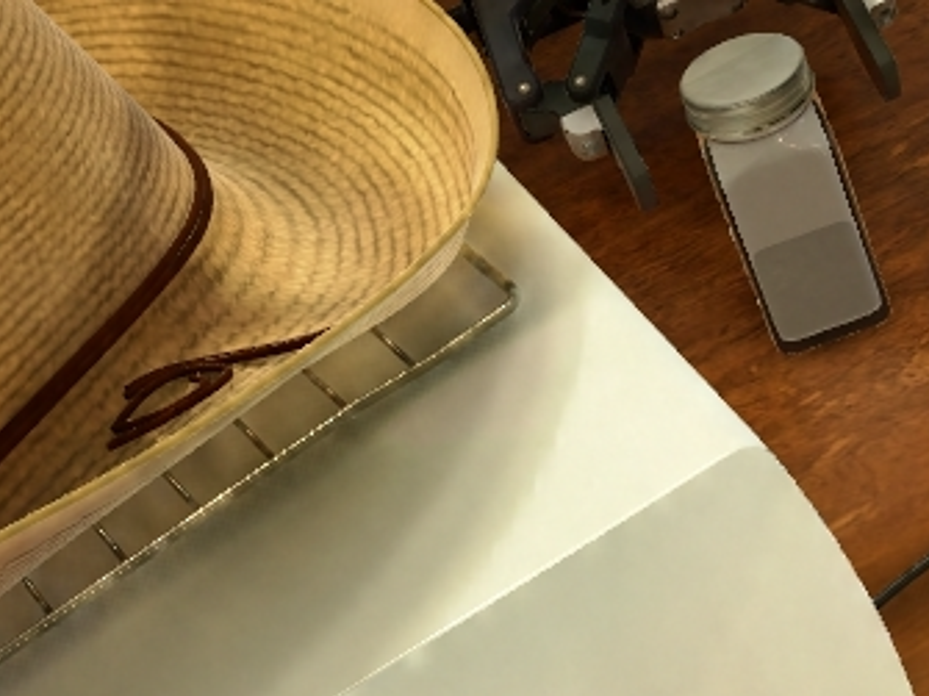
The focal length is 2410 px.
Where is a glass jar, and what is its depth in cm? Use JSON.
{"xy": [830, 250], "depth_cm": 81.7}
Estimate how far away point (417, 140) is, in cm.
62.2
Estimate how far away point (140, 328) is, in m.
0.55
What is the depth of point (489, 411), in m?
0.55
